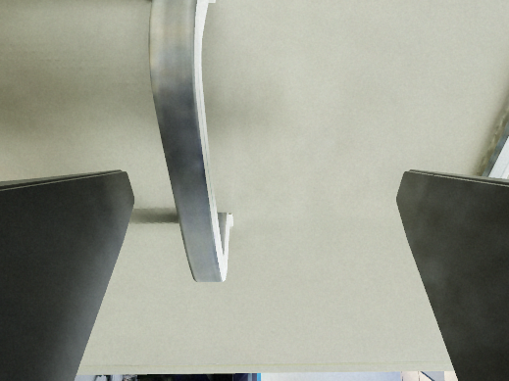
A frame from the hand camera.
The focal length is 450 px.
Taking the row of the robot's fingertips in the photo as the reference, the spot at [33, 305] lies below it.
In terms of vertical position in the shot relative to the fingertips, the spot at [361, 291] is further down.
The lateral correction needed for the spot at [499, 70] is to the right.
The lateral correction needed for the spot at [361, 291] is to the right.
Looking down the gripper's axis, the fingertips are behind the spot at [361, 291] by 2.1 centimetres.
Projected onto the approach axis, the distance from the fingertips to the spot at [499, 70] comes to 2.1 centimetres.
